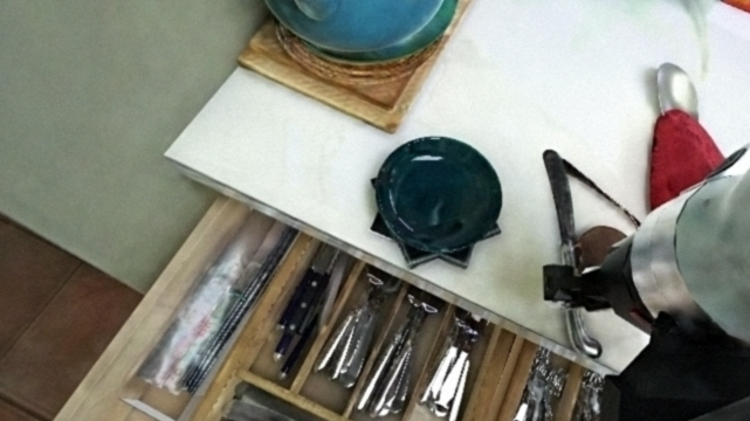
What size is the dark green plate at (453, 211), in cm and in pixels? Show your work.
Actual size ≈ 12.7 cm
Opposite edges: (375, 194), (501, 194)
Size in the image = 501 - 375 = 126 px
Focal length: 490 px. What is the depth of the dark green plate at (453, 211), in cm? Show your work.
Depth = focal length * actual size / size in the image = 490 * 12.7 / 126 = 49.4 cm
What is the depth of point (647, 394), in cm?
26.4
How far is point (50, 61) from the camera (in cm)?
34.9
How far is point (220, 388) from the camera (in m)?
0.542
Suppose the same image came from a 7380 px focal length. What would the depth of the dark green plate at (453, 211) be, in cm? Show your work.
Depth = focal length * actual size / size in the image = 7380 * 12.7 / 126 = 743.9 cm
